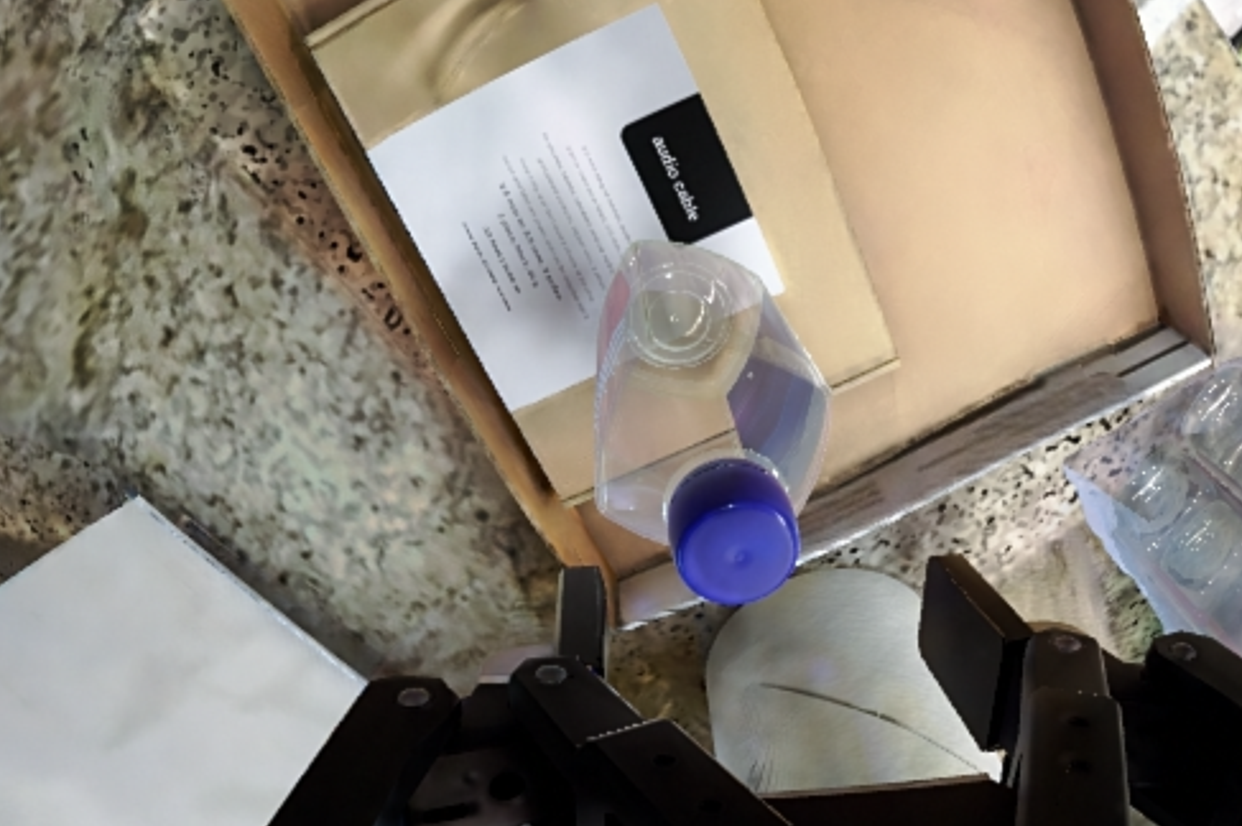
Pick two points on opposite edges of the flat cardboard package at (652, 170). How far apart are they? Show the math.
Actual size ≈ 16.1 cm
Endpoints: (436, 278), (800, 97)
Size in the image = sqrt((800 - 436)^2 + (278 - 97)^2) = 407 px
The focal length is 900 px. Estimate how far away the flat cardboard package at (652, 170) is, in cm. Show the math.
Distance from the camera = focal length * actual size / size in the image = 900 * 16.1 / 407 = 35.6 cm
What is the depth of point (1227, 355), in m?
0.400
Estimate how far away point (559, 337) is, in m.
0.365
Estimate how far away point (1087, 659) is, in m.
0.114
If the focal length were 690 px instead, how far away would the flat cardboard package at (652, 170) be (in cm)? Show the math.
Distance from the camera = focal length * actual size / size in the image = 690 * 16.1 / 407 = 27.3 cm
